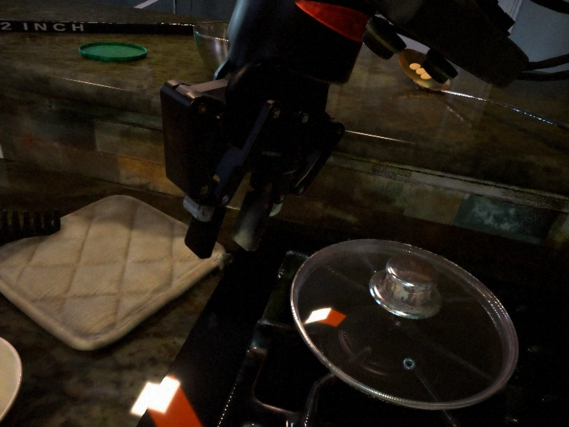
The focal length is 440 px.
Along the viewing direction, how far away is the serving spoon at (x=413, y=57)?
26.1 inches
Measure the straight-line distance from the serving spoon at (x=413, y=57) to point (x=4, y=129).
24.0 inches
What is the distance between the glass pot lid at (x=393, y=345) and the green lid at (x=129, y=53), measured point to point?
20.3 inches
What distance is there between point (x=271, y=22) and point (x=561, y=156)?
14.8 inches
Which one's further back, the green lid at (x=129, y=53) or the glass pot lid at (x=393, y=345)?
the green lid
